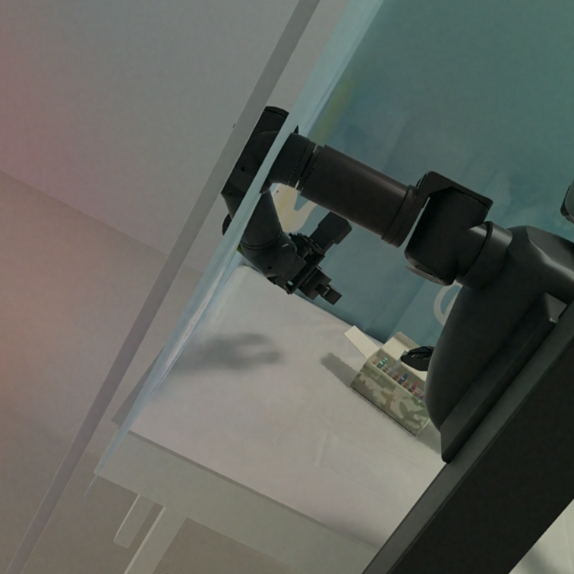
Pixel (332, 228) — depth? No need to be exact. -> 187 centimeters
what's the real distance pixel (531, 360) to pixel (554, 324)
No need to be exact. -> 6 centimeters
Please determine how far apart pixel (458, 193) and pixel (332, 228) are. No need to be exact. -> 43 centimeters
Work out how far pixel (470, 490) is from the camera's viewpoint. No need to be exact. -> 142 centimeters
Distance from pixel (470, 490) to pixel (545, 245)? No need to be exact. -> 37 centimeters
